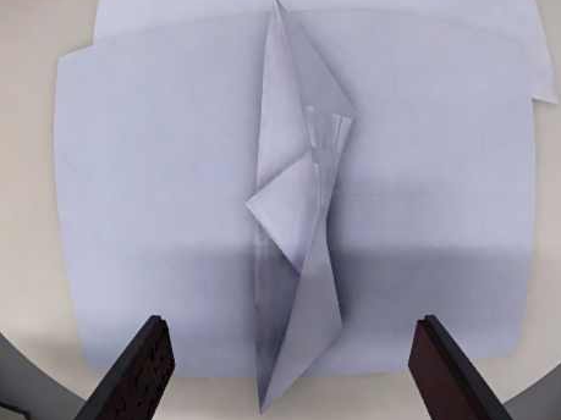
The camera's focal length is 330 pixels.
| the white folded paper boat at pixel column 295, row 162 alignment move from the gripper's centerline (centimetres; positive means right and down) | (+0.1, -5.1) |
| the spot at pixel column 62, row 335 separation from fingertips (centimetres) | 17.7 |
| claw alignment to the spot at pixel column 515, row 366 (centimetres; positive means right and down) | (+15.7, +7.5) |
